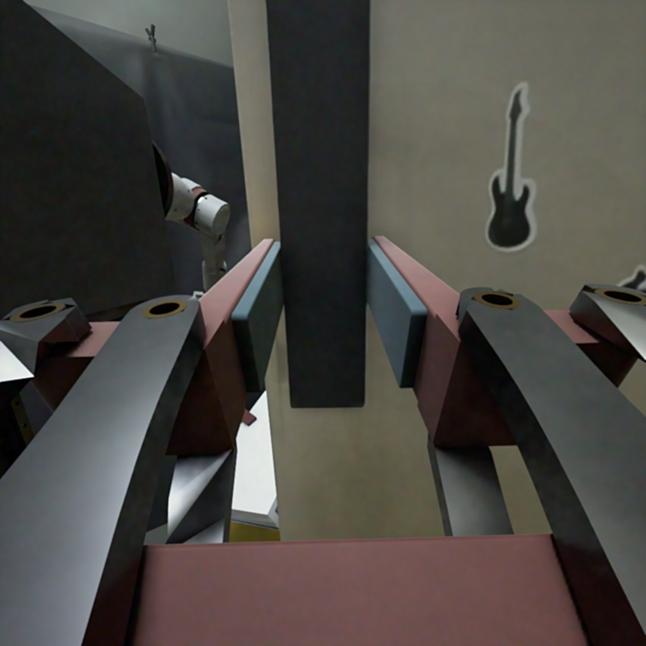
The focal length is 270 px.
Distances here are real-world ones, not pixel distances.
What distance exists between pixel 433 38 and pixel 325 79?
0.203 ft

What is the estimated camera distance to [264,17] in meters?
0.105

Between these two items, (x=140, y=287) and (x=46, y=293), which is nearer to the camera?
(x=46, y=293)

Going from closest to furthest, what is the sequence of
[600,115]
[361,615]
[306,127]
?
[361,615]
[306,127]
[600,115]

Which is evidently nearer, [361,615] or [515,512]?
[361,615]

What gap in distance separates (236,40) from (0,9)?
0.284 meters

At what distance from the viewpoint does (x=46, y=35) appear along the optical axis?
25.2cm

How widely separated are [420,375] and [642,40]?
16.2 cm

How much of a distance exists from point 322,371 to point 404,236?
7.1 cm

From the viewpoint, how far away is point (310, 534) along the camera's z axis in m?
0.170

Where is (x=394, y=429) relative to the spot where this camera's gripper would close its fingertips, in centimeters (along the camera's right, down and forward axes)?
(3.9, 8.1, 4.4)

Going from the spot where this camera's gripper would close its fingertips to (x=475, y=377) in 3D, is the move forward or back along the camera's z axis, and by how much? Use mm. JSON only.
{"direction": "back", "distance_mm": 65}

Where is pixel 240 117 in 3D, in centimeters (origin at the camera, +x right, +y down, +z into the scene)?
(-3.5, -8.6, 11.4)

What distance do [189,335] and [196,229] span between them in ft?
2.455

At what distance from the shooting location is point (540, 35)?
10.4cm

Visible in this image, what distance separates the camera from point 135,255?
1.176 ft

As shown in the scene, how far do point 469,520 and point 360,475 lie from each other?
133 millimetres

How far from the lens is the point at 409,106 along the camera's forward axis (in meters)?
0.111

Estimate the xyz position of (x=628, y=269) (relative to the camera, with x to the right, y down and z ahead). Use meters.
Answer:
(0.139, -0.024, 0.124)

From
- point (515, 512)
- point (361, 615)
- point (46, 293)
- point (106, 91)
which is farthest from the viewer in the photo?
point (106, 91)

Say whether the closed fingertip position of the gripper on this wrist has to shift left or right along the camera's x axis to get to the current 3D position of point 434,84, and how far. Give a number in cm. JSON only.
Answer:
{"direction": "right", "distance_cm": 4.4}

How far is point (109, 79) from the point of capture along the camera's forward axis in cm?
32.3

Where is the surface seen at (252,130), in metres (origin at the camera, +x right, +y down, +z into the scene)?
(-0.030, -0.082, 0.115)

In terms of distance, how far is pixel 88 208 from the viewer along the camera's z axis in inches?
11.46

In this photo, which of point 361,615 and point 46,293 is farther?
point 46,293

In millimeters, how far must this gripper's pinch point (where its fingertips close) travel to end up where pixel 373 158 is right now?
54

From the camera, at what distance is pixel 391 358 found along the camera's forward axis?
0.066 metres
